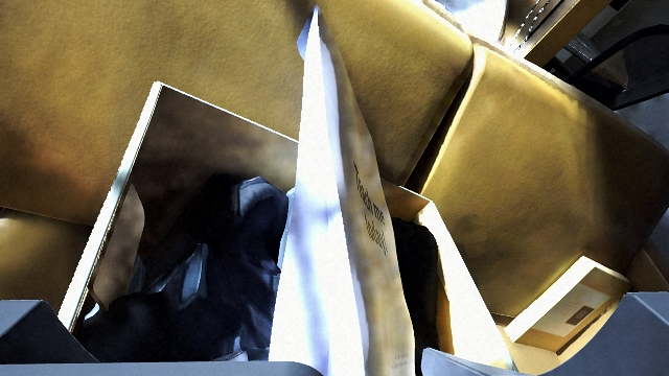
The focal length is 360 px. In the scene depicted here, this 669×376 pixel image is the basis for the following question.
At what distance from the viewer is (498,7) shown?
836 mm

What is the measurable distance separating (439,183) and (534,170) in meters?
0.161

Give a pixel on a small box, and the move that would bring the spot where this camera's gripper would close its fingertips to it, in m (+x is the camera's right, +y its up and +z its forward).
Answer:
[564,299], offset (0.463, -0.152, 0.567)

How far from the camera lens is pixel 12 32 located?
35.0 centimetres

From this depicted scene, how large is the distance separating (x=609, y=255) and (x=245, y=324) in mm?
760

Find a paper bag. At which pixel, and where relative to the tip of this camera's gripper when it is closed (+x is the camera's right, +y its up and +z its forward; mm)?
[335,267], offset (0, 24, 64)

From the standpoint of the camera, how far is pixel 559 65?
50.78 inches

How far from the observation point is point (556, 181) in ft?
1.951

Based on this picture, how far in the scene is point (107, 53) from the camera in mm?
373

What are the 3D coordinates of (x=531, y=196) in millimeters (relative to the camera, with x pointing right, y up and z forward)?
(328, -15, 595)

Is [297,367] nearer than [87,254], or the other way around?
[297,367]

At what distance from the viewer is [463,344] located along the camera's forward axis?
41.6cm

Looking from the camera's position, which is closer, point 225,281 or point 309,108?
point 309,108

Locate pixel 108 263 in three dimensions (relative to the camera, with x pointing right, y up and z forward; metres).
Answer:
(-0.150, -0.050, 0.236)

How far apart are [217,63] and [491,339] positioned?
0.428 m

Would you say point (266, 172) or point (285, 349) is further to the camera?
point (266, 172)

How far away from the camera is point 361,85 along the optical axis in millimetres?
449

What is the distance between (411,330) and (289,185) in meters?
0.229

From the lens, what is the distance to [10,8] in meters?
0.342
